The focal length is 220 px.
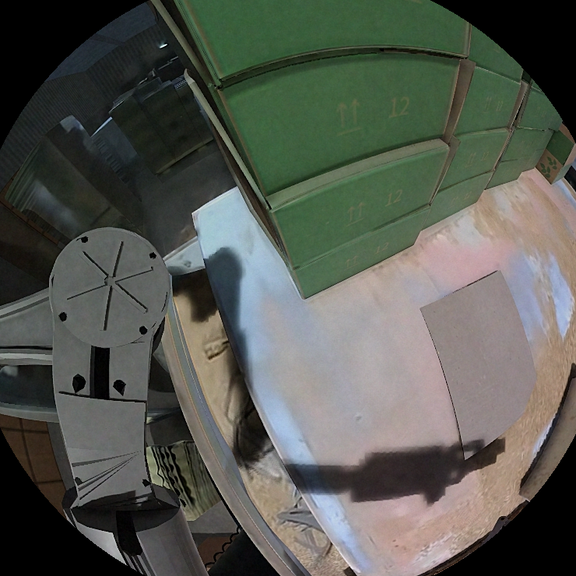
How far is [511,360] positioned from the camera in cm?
19.3

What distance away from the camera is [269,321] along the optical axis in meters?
0.299

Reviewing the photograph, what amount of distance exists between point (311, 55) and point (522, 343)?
426 mm

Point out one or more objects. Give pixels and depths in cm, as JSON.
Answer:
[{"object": "cardboard sheet", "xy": [487, 373], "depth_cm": 20.0}, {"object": "packed carton", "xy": [326, 216], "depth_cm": 16.9}]

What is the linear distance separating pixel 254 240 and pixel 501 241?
45.9cm

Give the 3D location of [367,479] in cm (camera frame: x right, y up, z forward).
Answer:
(10.0, -24.1, 19.2)

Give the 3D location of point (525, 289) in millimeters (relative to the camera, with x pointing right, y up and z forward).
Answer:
(412, -1, 225)

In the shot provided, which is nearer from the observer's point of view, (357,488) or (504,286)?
(357,488)

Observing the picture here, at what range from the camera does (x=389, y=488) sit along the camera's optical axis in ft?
0.587

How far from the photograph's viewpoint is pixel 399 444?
0.202 metres

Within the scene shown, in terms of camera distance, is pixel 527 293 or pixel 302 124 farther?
pixel 527 293

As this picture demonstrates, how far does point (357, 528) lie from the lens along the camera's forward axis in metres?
0.158

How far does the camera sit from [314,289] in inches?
11.27

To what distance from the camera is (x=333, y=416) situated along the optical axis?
235 millimetres

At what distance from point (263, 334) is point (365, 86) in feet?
0.942

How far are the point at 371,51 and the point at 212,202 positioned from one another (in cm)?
41.2

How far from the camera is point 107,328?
67 mm

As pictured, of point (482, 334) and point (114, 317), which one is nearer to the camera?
point (114, 317)
